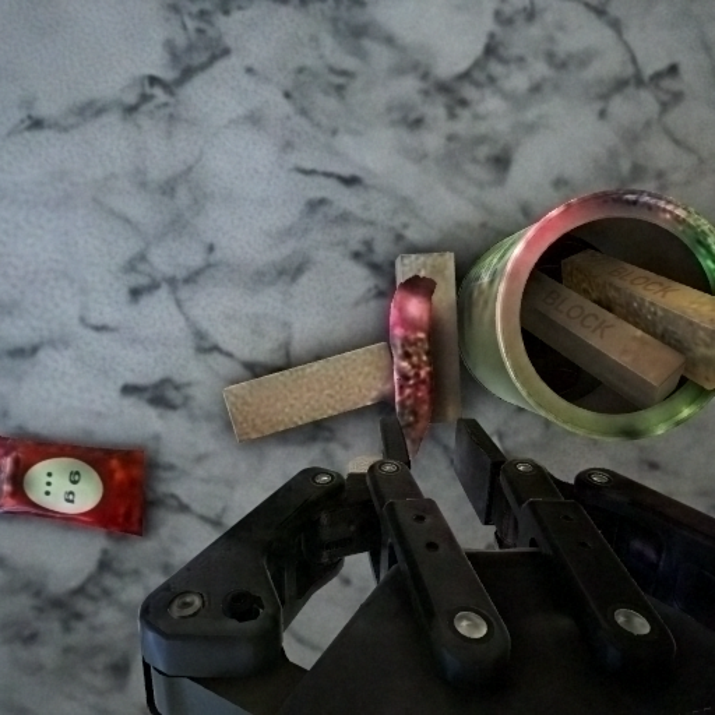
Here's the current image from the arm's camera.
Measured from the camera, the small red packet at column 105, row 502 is 0.202 m away.
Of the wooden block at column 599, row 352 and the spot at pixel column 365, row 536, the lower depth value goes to the spot at pixel column 365, row 536.
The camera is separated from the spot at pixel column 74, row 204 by 0.204 m.
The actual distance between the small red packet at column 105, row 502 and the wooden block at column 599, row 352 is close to 0.215 m.
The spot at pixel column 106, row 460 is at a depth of 0.204 m.
